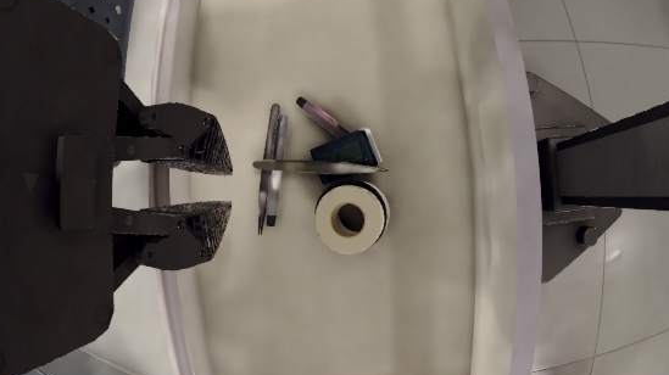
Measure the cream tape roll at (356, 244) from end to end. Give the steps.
Physical size: about 4.8 cm
Opposite edges: (324, 243), (373, 194)
Apparent size = sqrt((373 - 324)^2 + (243 - 194)^2) = 69 px
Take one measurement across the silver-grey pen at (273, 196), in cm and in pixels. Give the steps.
Physical size: about 3.9 cm
Opposite edges: (271, 215), (276, 170)
Apparent size = sqrt((276 - 271)^2 + (215 - 170)^2) = 45 px
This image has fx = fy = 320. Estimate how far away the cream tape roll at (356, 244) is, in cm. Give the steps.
Depth = focal length * physical size / apparent size = 320 * 4.8 / 69 = 22.3 cm
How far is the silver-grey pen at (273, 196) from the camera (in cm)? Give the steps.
Depth = focal length * physical size / apparent size = 320 * 3.9 / 45 = 27.7 cm
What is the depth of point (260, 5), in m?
0.301
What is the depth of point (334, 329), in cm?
27.0
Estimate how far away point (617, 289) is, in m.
0.898
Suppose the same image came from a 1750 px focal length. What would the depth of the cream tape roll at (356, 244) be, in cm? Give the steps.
Depth = focal length * physical size / apparent size = 1750 * 4.8 / 69 = 121.7 cm
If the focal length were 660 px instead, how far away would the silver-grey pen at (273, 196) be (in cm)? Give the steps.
Depth = focal length * physical size / apparent size = 660 * 3.9 / 45 = 57.2 cm
